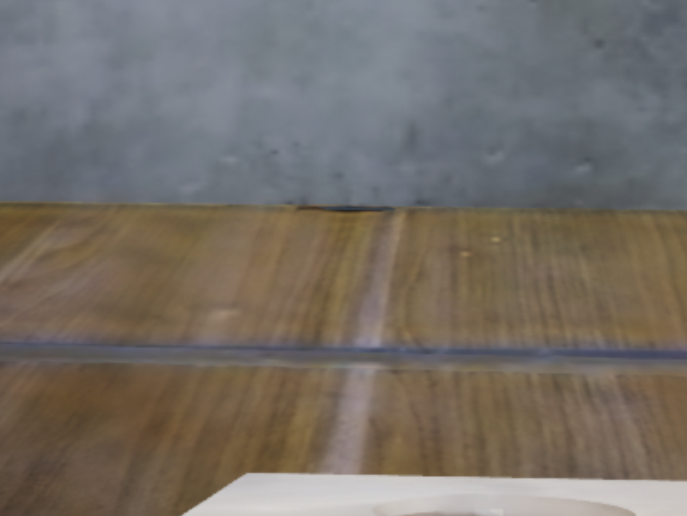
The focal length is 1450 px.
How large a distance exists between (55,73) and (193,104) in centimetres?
7.7

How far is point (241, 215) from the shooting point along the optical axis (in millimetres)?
784

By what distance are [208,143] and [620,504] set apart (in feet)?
2.437

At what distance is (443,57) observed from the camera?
78.0cm

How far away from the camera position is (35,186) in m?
0.829

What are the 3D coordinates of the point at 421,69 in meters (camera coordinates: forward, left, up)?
(0.783, -0.042, 0.102)

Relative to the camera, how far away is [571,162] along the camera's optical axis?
2.583 feet

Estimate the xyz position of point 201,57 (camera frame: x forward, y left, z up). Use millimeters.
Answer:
(796, 77, 109)

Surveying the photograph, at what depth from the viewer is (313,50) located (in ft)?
2.583

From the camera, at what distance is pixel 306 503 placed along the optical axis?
7.6cm

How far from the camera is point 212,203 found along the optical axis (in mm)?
809

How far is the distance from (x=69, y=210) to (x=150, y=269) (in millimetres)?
120

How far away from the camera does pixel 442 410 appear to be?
530 millimetres

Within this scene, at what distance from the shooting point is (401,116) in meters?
0.792

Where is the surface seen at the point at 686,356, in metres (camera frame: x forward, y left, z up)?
(0.576, -0.137, -0.040)

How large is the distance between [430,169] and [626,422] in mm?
306

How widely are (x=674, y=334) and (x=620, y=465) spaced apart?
131 millimetres
